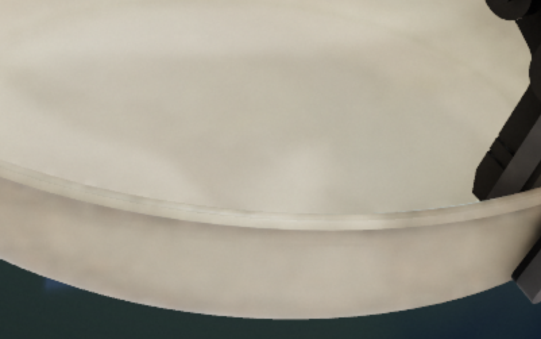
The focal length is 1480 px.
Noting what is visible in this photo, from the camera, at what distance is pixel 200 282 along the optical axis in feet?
0.886

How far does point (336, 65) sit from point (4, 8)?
0.089 meters

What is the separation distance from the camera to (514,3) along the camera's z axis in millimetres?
269

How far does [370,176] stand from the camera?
335 millimetres

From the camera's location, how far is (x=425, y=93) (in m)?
0.376

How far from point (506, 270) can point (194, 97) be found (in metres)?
0.105

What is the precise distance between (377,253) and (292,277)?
16mm

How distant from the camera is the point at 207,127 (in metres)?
0.349

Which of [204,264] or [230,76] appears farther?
[230,76]

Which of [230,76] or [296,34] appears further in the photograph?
[296,34]

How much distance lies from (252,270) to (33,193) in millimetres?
42

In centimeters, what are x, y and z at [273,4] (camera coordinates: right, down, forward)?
(0.1, -4.7, 41.7)

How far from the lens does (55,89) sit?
1.177 ft

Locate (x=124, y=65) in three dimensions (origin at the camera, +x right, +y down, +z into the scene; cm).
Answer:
(-3.7, -2.6, 37.4)

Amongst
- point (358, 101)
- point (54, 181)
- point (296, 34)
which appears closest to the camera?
point (54, 181)

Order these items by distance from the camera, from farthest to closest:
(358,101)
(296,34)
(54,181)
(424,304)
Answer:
(296,34)
(358,101)
(424,304)
(54,181)

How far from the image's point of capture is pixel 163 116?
0.352 m

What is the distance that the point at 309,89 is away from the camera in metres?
0.372

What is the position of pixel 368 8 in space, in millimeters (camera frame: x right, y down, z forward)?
(28, -46, 417)

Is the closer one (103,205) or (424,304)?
(103,205)

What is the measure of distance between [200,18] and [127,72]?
1.62 inches

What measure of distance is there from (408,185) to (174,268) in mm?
82

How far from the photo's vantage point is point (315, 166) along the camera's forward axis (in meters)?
0.337
